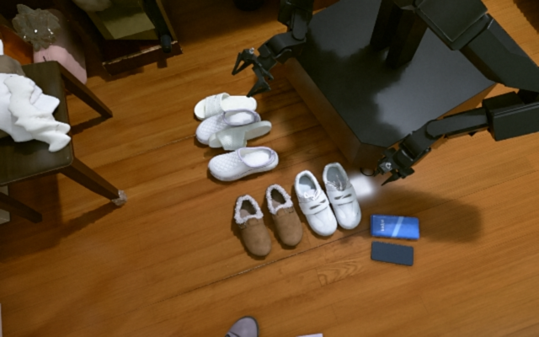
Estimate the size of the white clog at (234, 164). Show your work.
Physical size ≈ 26.5 cm
Edges: (210, 172), (276, 152)
Size in pixels = √((276 − 210)² + (172 − 152)²) = 69 px
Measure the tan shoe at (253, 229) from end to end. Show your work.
Physical size ≈ 23.6 cm
Edges: (240, 195), (264, 256)
Size in pixels = √((264 − 240)² + (256 − 195)²) = 66 px
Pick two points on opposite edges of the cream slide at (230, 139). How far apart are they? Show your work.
Physical size ≈ 25.5 cm
Edges: (208, 144), (269, 131)
Size in pixels = √((269 − 208)² + (144 − 131)²) = 62 px
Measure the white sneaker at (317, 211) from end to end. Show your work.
Physical size ≈ 24.9 cm
Edges: (299, 173), (329, 235)
Size in pixels = √((329 − 299)² + (235 − 173)²) = 69 px
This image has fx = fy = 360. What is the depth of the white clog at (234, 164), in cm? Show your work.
Depth = focal length × physical size ÷ size in pixels = 360 × 26.5 ÷ 69 = 138.3 cm
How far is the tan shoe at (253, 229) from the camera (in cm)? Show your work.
Depth = focal length × physical size ÷ size in pixels = 360 × 23.6 ÷ 66 = 128.7 cm
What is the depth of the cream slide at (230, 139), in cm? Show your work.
Depth = focal length × physical size ÷ size in pixels = 360 × 25.5 ÷ 62 = 148.1 cm
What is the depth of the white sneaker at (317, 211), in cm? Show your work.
Depth = focal length × physical size ÷ size in pixels = 360 × 24.9 ÷ 69 = 129.9 cm
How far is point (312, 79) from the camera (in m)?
1.302
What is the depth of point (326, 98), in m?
1.274
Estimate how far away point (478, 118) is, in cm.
95.5
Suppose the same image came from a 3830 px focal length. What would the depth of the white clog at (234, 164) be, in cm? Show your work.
Depth = focal length × physical size ÷ size in pixels = 3830 × 26.5 ÷ 69 = 1470.9 cm
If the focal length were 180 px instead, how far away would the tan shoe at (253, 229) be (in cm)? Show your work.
Depth = focal length × physical size ÷ size in pixels = 180 × 23.6 ÷ 66 = 64.4 cm
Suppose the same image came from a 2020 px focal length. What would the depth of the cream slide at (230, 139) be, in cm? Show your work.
Depth = focal length × physical size ÷ size in pixels = 2020 × 25.5 ÷ 62 = 830.8 cm
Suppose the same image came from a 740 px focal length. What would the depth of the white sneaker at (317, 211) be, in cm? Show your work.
Depth = focal length × physical size ÷ size in pixels = 740 × 24.9 ÷ 69 = 267.0 cm
